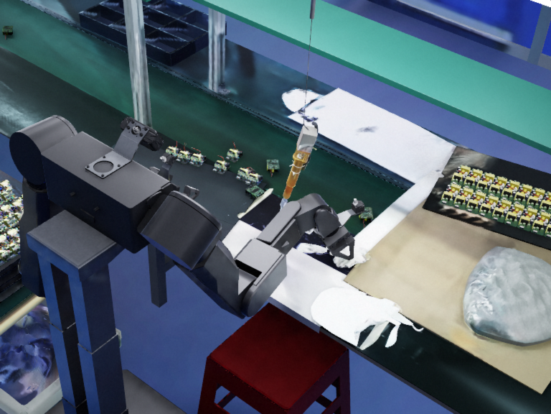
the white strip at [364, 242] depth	2.23 meters
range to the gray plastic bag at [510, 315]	1.99 meters
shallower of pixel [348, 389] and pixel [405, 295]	pixel [405, 295]
